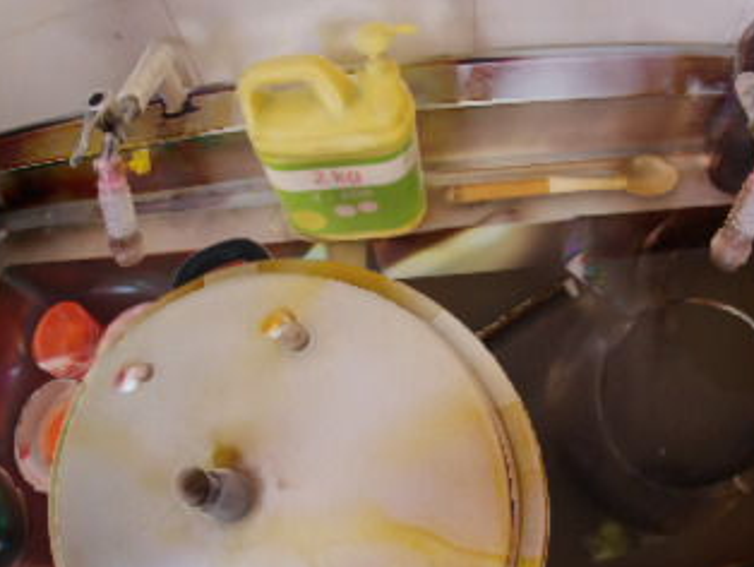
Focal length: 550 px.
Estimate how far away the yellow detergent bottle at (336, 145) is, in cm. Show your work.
Physical size ≈ 14.5 cm
Endpoints: (259, 158), (417, 132)
Apparent size = √((417 − 259)² + (158 − 132)²) = 160 px
Depth = focal length × physical size ÷ apparent size = 550 × 14.5 ÷ 160 = 49.8 cm
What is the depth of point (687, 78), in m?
0.55
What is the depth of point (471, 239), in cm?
62.2
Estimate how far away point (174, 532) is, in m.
0.23
